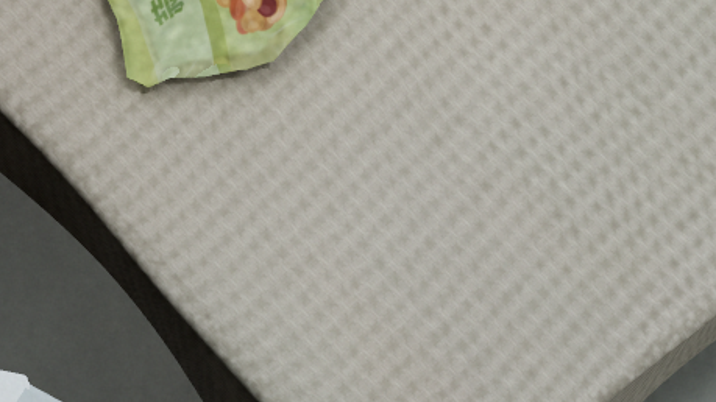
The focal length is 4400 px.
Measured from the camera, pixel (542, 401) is 2.0 metres away.
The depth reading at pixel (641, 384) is 2.1 metres.
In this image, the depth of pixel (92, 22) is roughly 2.1 metres.
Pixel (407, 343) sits 2.0 metres from the camera.
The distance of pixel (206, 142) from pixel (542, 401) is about 0.2 metres.
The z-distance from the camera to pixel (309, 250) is 2.0 metres.
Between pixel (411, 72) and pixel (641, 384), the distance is 0.2 metres.
